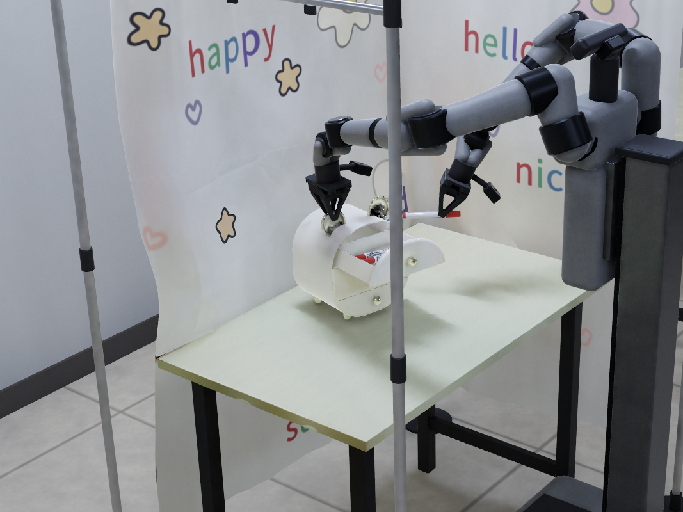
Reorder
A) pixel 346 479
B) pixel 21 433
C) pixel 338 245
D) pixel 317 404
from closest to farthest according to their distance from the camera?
1. pixel 317 404
2. pixel 338 245
3. pixel 346 479
4. pixel 21 433

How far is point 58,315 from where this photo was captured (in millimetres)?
4270

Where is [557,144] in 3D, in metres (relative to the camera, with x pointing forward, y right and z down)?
(2.585, 0.434, -0.223)

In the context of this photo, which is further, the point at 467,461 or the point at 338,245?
the point at 467,461

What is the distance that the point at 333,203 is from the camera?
298.0cm

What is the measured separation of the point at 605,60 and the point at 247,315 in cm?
104.0

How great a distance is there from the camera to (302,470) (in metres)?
3.827

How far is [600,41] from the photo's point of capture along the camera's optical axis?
2631 millimetres

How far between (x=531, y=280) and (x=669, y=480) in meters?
0.893

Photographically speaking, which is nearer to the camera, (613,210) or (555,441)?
(613,210)

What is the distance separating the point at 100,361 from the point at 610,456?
1176 millimetres

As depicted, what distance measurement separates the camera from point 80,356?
172.18 inches

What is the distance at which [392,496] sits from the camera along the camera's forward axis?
3.685 metres

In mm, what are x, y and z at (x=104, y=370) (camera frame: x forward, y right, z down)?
(2901, -531, 257)

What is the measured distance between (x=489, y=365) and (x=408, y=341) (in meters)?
0.196

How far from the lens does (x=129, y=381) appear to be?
4.363m

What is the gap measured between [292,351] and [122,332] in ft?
5.645

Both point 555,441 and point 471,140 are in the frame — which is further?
point 555,441

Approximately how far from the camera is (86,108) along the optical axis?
163.80 inches

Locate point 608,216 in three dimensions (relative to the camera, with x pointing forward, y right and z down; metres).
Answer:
(2.728, 0.565, -0.083)

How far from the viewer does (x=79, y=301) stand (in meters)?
4.326

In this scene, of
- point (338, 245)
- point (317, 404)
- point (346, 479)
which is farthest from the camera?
point (346, 479)

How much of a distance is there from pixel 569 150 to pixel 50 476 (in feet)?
6.613
